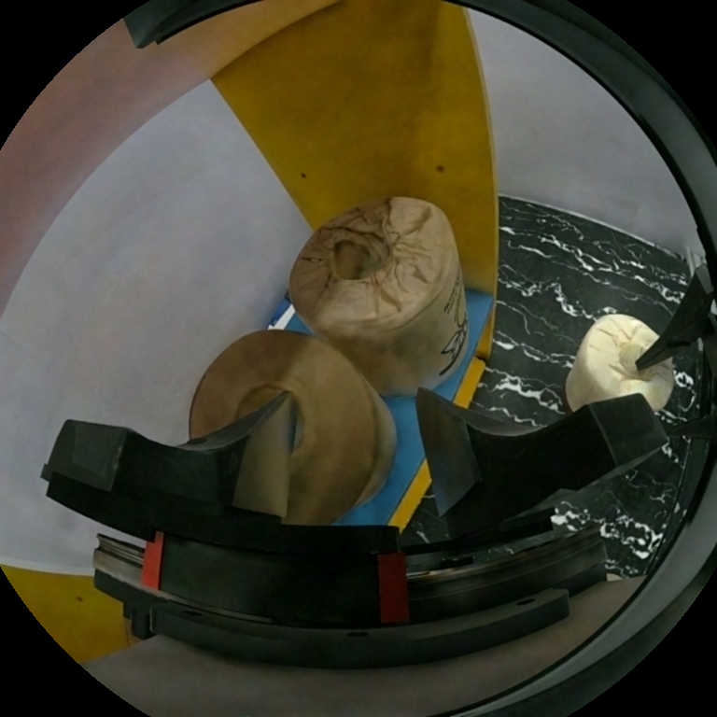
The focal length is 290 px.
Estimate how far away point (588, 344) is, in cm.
21.6
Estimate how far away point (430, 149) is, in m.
0.141
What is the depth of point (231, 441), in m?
0.075
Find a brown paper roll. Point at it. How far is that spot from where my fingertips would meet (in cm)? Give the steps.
Where the fingertips would meet: at (359, 387), depth ≈ 14.2 cm
Brown paper roll: at (382, 251), depth ≈ 17.3 cm
Ahead = object depth − fingertip depth = 17.3 − 14.2 = 3.1 cm
Right of the fingertips ≈ 1.5 cm
Down from the fingertips ≈ -8.2 cm
Total distance = √(ahead² + right² + down²) = √(3.1² + 1.5² + (-8.2)²) = 8.9 cm
